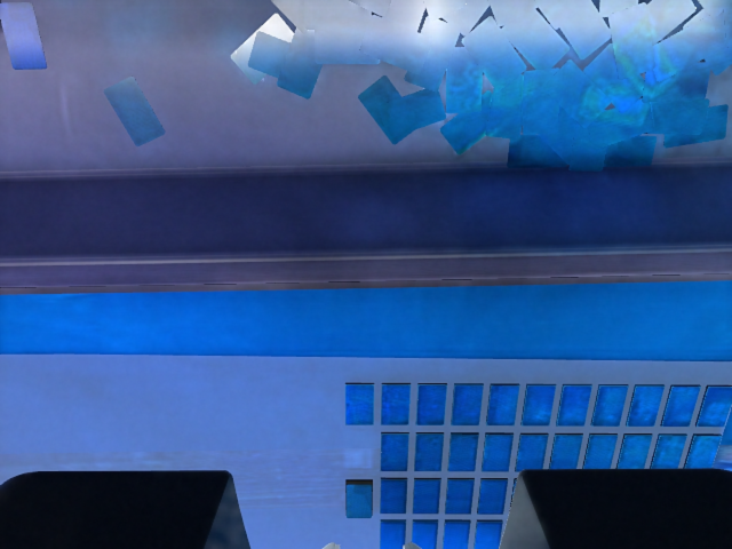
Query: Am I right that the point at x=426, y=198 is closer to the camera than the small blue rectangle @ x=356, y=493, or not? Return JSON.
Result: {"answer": true}
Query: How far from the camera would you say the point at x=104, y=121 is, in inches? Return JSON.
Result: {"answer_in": 5.3}
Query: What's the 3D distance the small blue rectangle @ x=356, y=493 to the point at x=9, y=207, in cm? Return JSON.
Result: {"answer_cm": 11.3}
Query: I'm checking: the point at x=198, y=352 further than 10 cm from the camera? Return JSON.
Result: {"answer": true}
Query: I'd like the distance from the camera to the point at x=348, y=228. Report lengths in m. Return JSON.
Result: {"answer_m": 0.125}
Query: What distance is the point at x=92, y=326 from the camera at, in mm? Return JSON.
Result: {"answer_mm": 153}
